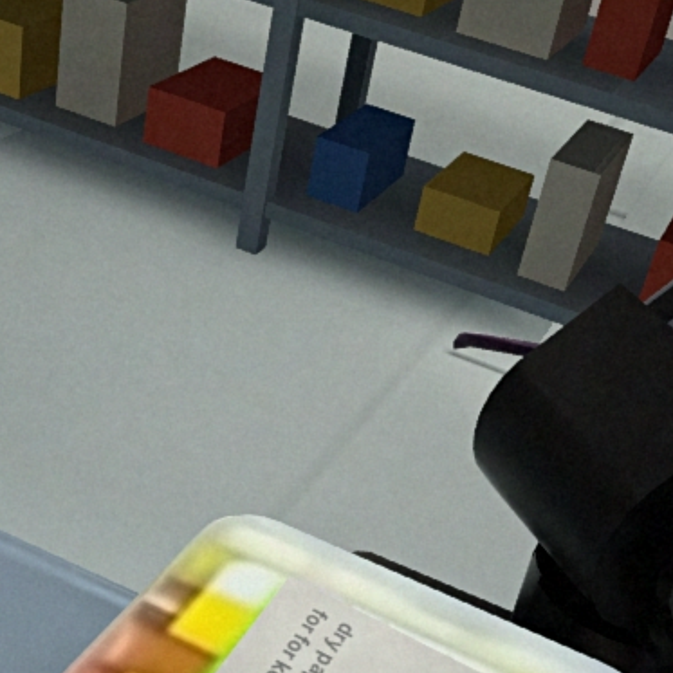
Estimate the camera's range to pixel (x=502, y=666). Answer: ~19.2 centimetres
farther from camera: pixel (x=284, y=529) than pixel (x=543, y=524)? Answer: no
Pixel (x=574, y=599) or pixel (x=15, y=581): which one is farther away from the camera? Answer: pixel (x=574, y=599)
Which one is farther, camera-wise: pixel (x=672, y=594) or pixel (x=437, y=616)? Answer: pixel (x=672, y=594)
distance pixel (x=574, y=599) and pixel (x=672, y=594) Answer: ~6.2 centimetres
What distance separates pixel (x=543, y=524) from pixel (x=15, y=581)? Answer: ~15.8 centimetres
